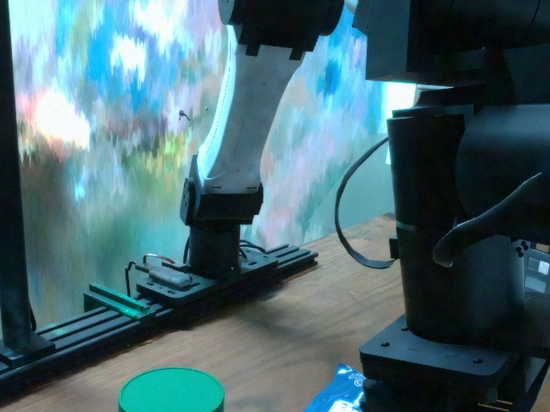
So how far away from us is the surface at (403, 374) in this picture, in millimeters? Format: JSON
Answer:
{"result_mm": 248}
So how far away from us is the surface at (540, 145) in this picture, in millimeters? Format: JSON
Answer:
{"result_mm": 179}
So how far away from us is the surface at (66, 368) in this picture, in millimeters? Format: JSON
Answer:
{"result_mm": 526}
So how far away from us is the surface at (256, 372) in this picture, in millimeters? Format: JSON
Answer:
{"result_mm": 549}
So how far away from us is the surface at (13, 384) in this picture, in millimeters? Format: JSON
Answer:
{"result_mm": 491}
